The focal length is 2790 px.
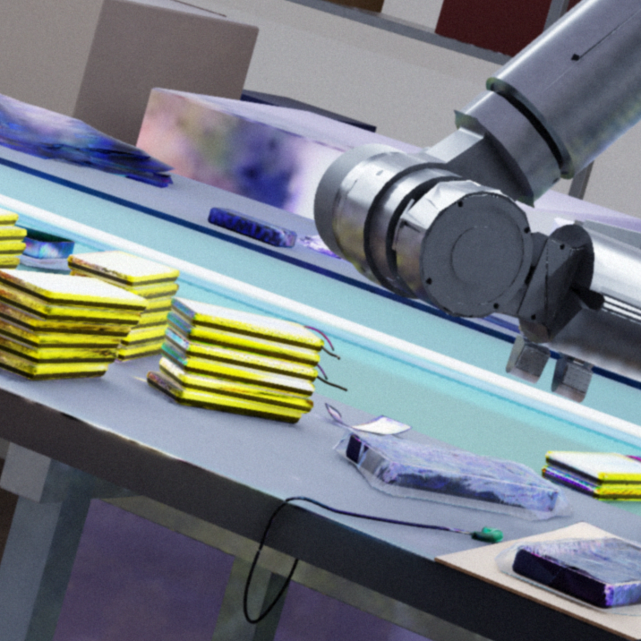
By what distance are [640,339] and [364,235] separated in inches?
6.65

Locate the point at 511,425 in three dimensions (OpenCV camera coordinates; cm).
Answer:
(17.1, 9.4, 249.9)

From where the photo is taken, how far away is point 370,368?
8.517ft

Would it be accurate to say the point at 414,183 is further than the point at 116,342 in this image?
No

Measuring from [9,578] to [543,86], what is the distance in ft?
2.220

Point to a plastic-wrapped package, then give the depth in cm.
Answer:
(386, 454), 204.8 cm

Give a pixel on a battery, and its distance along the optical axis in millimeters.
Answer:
(213, 323), 2130 millimeters

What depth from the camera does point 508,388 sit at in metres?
2.628

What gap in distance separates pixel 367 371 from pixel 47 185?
820mm

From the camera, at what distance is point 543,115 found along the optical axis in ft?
5.287

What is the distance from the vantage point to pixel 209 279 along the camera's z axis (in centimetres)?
279.0

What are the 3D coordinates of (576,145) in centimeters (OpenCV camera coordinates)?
(14.9, -10.2, 162.2)

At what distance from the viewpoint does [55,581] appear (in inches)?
82.19

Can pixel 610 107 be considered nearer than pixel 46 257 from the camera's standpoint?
Yes

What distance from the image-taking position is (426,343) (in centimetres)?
286.4

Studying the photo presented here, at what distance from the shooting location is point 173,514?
242.7 centimetres

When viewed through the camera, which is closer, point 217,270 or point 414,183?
point 414,183

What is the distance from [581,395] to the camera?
2021 mm

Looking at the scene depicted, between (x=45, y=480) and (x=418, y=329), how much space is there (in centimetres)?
96.8
